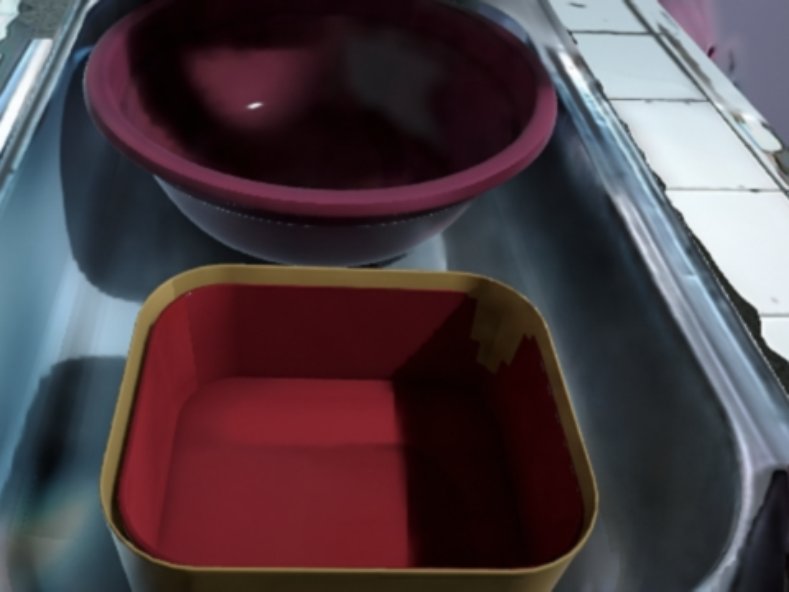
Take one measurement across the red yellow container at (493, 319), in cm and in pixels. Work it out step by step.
Real size ≈ 21.0 cm
Opposite edges: (110, 428), (578, 428)
Size in pixels = 578 − 110 = 468 px
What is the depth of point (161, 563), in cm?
27.3
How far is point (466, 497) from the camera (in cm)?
39.7
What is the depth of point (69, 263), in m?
0.497
